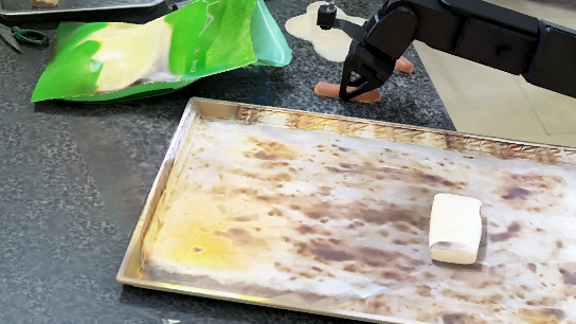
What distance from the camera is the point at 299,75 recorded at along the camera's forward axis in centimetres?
219.0

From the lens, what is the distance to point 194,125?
2.037m

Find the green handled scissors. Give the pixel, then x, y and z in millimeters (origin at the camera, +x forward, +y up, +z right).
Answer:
(2, 32), at (2234, 207, -456)

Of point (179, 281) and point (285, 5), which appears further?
point (285, 5)

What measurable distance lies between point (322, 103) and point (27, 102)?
44.2 centimetres

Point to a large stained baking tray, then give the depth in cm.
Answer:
[298, 209], 189.2 cm

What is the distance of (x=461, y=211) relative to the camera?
1865 millimetres

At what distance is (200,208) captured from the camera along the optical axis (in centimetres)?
187.9

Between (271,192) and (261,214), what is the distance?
5.4 centimetres

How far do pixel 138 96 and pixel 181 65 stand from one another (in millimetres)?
82

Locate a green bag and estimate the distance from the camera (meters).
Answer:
(114, 66), 2.068 meters

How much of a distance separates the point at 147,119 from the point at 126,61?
0.302 feet

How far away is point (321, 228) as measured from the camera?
6.102ft

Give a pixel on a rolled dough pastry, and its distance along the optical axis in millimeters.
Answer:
(463, 240), 1815 millimeters

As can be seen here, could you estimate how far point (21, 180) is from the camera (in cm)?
191.2

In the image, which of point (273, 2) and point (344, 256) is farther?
point (273, 2)

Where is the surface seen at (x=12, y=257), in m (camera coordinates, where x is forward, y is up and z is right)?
(1.772, -0.121, -0.350)

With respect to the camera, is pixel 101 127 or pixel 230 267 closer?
pixel 230 267

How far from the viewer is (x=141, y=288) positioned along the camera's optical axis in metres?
1.738

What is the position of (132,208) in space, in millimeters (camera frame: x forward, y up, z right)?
(1876, -62, -208)

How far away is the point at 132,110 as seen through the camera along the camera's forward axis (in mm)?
2076
